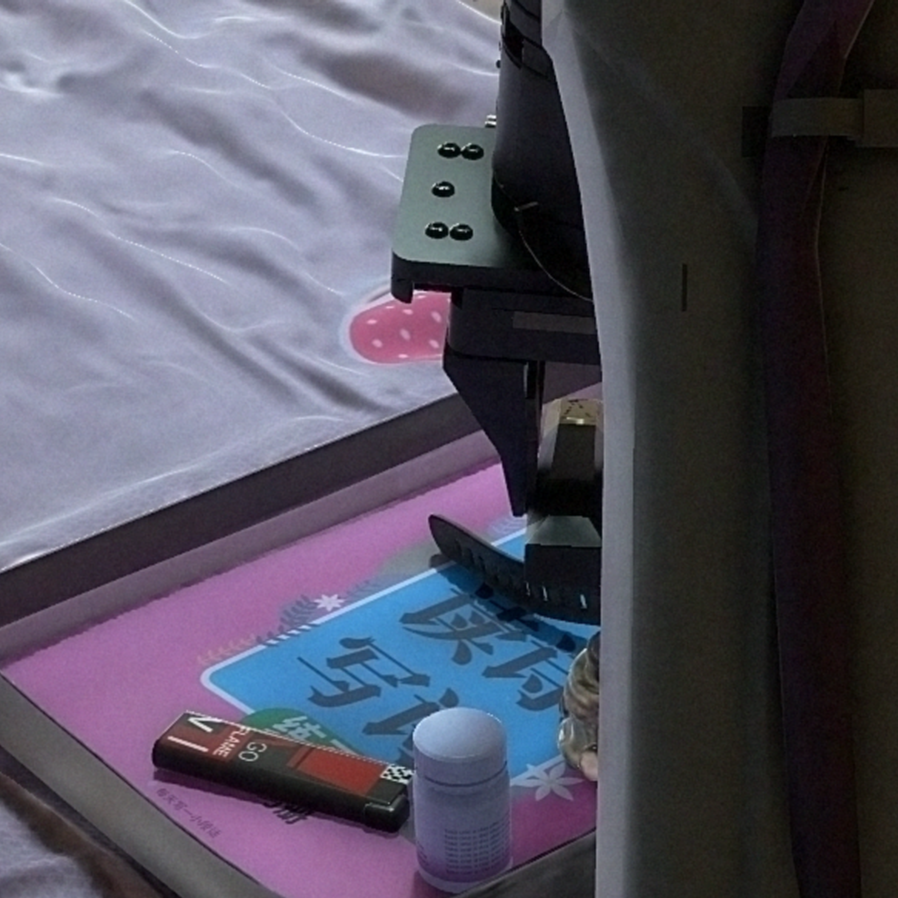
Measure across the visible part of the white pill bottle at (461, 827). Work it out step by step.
Real span ≈ 2.7 cm
Edge pixels: (414, 828), (511, 826)
Span in pixels = sqrt((511 - 414)^2 + (828 - 826)^2) = 97 px
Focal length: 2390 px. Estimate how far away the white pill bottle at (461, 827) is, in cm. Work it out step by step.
Depth = focal length * real span / span in pixels = 2390 * 2.7 / 97 = 66.5 cm
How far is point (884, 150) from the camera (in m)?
0.25
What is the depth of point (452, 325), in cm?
59.4
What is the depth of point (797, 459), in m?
0.25
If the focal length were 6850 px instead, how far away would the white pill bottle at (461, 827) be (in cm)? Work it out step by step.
Depth = focal length * real span / span in pixels = 6850 * 2.7 / 97 = 190.7 cm
